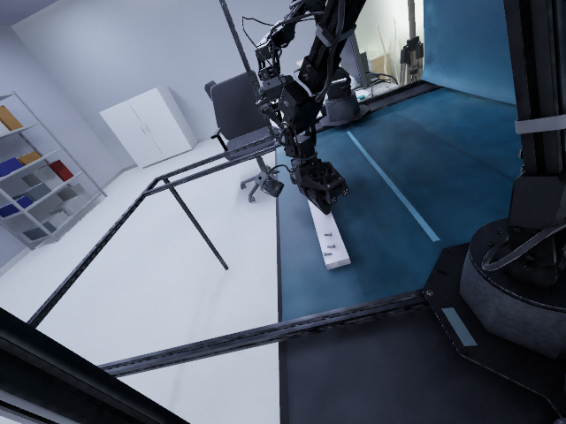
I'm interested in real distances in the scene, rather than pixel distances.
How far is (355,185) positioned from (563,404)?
0.504 m

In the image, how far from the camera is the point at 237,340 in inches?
15.38

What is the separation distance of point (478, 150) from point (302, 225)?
1.491 ft

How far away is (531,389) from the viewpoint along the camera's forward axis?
23.4cm

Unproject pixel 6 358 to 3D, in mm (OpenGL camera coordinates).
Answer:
(-101, -54, -92)

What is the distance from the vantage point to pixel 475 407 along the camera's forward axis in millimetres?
258

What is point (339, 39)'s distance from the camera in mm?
279

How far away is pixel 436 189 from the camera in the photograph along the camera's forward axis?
0.538 meters

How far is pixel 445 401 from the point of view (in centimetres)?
26.9

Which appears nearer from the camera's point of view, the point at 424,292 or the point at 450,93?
the point at 424,292

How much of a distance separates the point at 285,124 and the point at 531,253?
14.31 inches

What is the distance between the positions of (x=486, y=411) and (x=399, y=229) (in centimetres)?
28.7

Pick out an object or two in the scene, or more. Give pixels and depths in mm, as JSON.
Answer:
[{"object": "white board", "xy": [340, 259], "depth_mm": 454}]

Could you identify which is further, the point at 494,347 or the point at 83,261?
the point at 83,261

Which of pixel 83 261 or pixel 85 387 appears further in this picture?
pixel 83 261

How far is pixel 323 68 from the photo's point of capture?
31.9 centimetres

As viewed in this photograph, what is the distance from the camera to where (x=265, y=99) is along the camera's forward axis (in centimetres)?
71.8

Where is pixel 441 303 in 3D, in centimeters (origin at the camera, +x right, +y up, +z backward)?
(20.4, -11.7, -32.1)
